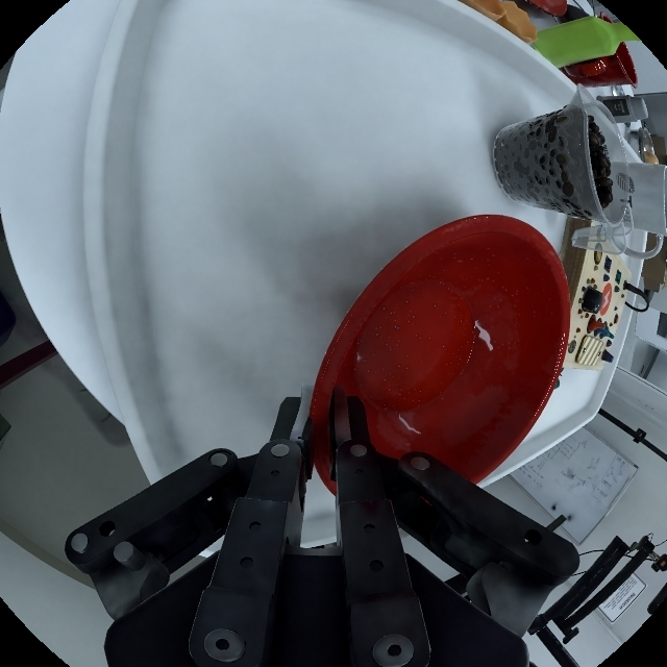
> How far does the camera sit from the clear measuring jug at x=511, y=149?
Approx. 146 mm.
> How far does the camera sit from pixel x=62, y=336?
Approx. 128 mm.
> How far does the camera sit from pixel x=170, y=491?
Approx. 61 mm.
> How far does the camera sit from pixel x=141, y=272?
Approx. 131 mm.
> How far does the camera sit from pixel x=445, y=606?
Approx. 35 mm.
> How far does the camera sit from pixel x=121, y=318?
Approx. 119 mm.
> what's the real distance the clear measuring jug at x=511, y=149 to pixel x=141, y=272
Approx. 242 mm.
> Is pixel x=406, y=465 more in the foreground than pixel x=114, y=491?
Yes.
